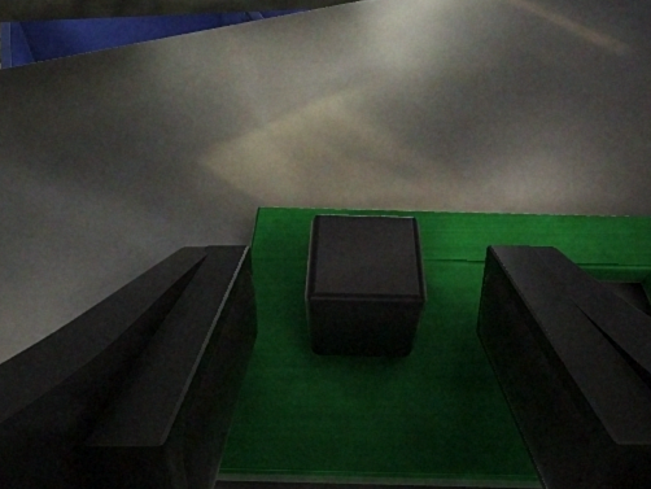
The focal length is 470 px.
distance from camera to pixel column 196, row 175 (centimeters) ... 14.7
pixel column 52, row 53 vs pixel column 305, row 429 farther ... pixel column 52, row 53
pixel column 46, row 82 distance from viewpoint (centimeters) ... 17.9
pixel column 387, row 70 distance from viewpoint (centimeters) ... 18.3
pixel column 9, row 481 observed depth (centimeters) ... 3.9
pixel column 9, row 481 / pixel column 196, row 175 distance (centimeters) ... 11.5
pixel column 396, row 179 depth (centimeters) ... 14.5
